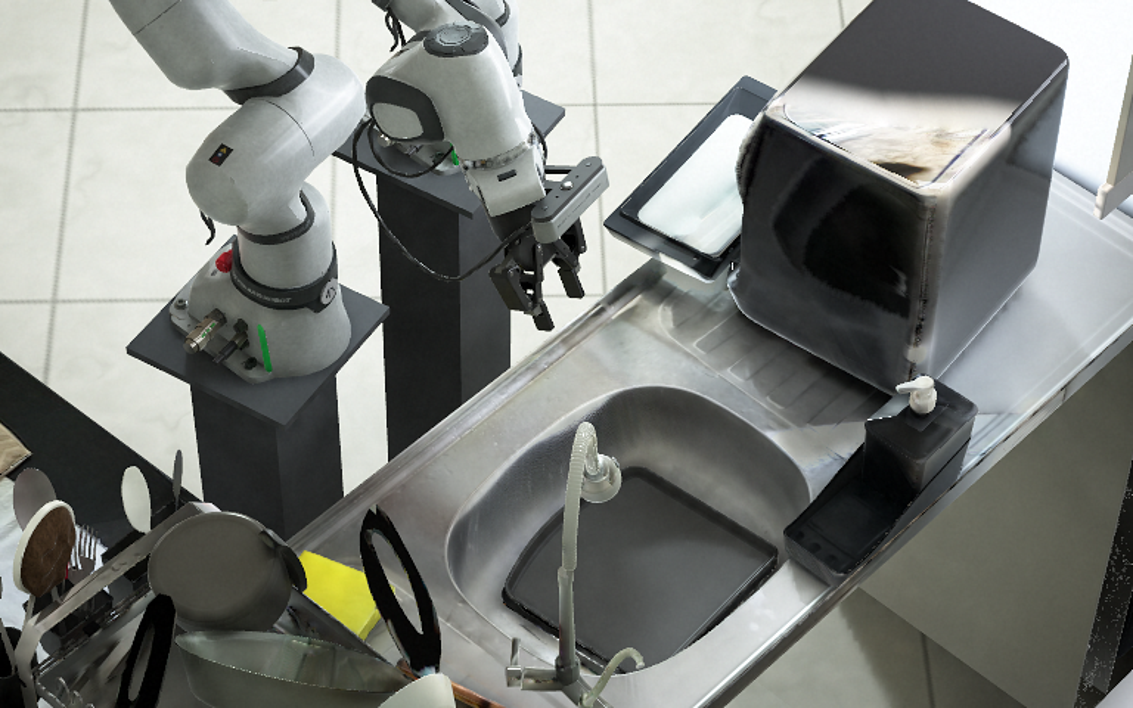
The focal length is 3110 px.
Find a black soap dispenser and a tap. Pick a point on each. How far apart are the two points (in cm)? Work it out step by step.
Black soap dispenser: at (893, 435), depth ≈ 356.0 cm
Tap: at (601, 480), depth ≈ 331.7 cm
Gap in the image plane ≈ 34.0 cm
Depth gap = 356.0 - 331.7 = 24.3 cm
Total distance = √(gap in the image plane² + depth gap²) = √(34.0² + 24.3²) = 41.8 cm
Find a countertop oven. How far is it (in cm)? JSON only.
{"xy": [841, 248], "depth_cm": 360.2}
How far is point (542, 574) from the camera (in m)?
3.707
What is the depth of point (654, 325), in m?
3.840
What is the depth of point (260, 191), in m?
3.487
